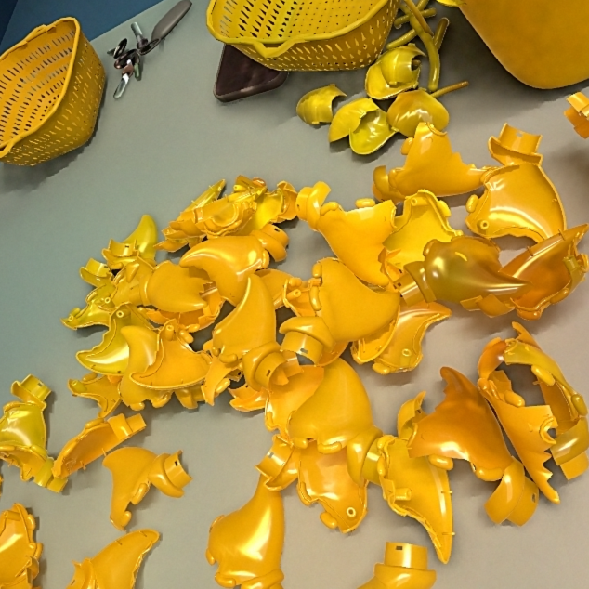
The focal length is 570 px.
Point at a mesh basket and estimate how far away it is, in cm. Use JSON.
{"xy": [55, 124], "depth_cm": 59.7}
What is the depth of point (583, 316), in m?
0.316
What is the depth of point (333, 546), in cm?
32.8
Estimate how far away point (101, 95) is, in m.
0.680
